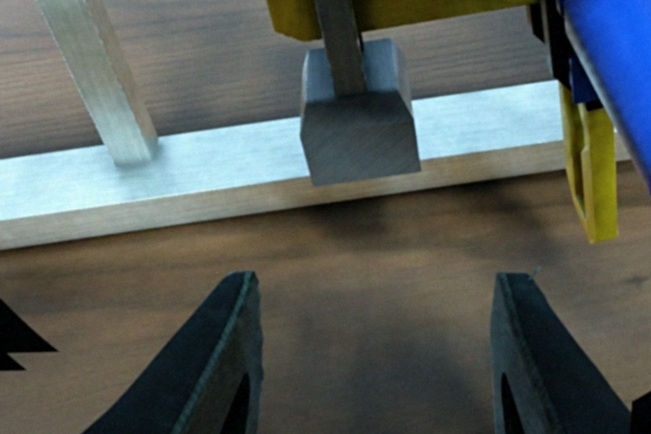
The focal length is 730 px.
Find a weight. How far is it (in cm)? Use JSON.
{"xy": [374, 114], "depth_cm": 13.7}
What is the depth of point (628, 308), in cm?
21.6
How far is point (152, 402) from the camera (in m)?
0.080
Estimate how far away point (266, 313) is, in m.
0.229
